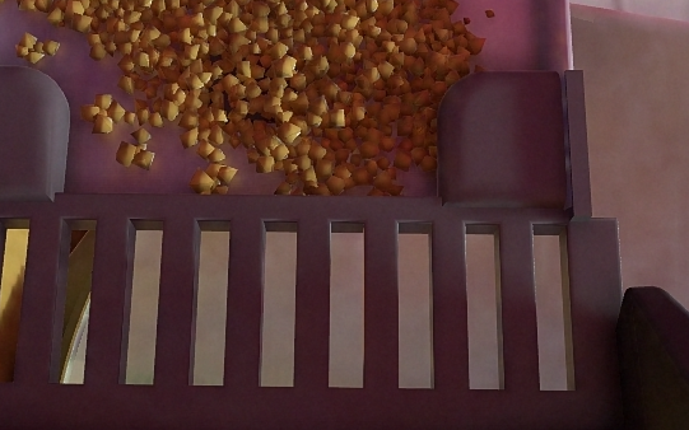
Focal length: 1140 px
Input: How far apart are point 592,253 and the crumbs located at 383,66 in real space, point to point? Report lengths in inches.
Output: 1.0 inches
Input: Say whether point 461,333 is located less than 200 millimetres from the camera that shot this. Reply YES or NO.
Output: YES
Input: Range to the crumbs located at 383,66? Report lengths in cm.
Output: 10.7 centimetres
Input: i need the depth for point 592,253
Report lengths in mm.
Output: 103 millimetres
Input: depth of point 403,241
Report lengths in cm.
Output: 25.6 centimetres
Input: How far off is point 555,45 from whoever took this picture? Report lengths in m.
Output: 0.108 metres
